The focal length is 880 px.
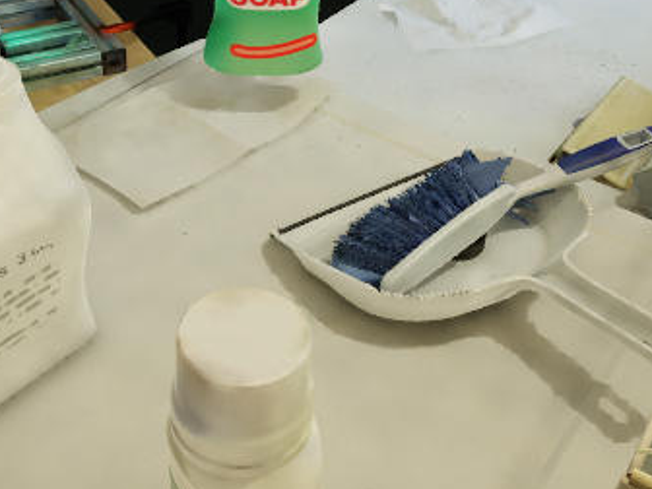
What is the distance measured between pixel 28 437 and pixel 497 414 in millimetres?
331

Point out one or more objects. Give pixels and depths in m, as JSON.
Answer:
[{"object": "crumpled white tissue", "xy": [482, 10], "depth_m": 1.351}]

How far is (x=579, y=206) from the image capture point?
30.45 inches

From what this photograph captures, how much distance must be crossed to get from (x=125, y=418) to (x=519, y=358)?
301 mm

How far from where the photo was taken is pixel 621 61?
1261 millimetres

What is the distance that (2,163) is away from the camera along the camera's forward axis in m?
0.541

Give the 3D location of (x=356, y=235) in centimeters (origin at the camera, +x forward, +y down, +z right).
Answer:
(73.8, -0.8, 2.5)

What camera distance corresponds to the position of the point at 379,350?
688mm

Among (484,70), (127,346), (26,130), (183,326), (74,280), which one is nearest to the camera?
(183,326)

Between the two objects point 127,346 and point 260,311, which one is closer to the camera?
point 260,311

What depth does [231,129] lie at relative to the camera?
0.896 m

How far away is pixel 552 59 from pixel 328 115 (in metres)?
0.463

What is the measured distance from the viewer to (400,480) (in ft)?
1.971

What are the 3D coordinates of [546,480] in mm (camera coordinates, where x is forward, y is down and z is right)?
(608, 158, 147)

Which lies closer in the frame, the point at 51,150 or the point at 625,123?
the point at 51,150

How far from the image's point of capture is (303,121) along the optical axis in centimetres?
92.7

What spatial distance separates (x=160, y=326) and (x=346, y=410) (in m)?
0.161

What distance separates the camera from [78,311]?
2.075 ft
